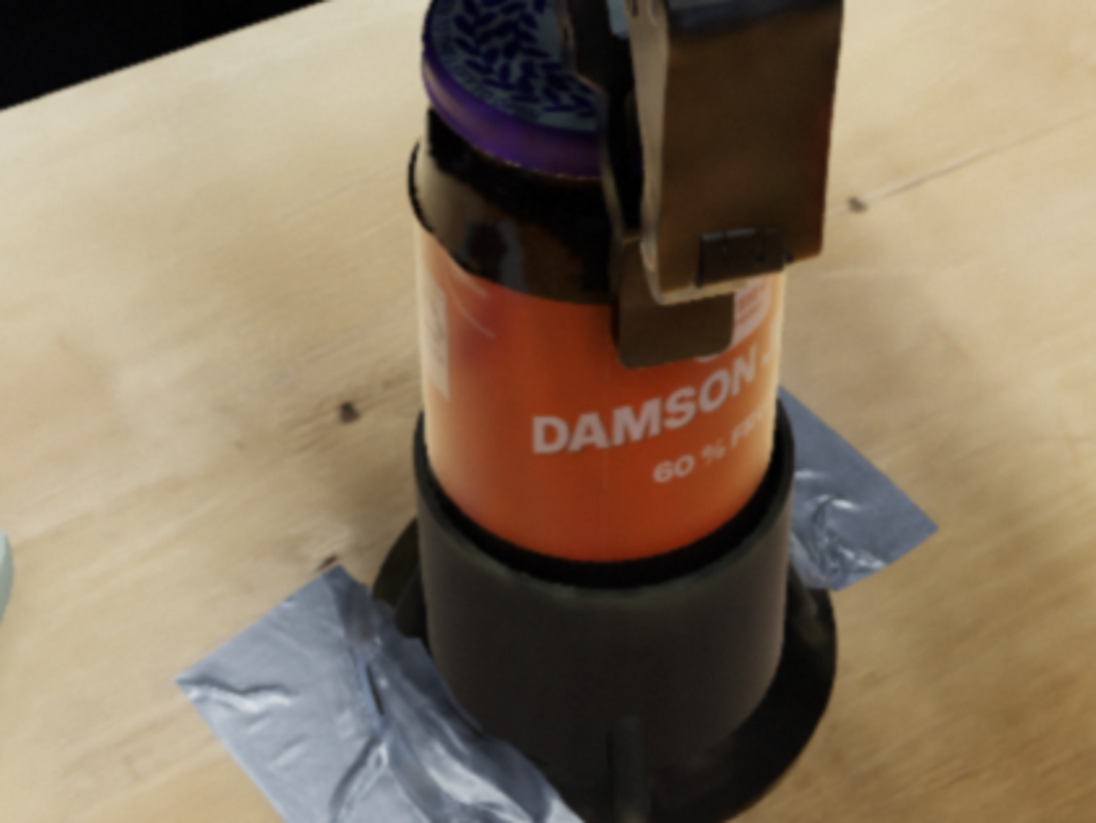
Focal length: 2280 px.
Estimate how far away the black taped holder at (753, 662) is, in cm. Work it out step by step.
Physical span ≈ 10.0 cm
Edges: (396, 619), (832, 606)
Apparent span = sqrt((832 - 396)^2 + (619 - 606)^2) = 436 px
Depth = focal length * physical span / apparent span = 2280 * 10.0 / 436 = 52.3 cm
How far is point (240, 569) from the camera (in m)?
0.533
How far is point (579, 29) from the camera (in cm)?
36.5
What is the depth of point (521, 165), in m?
0.392
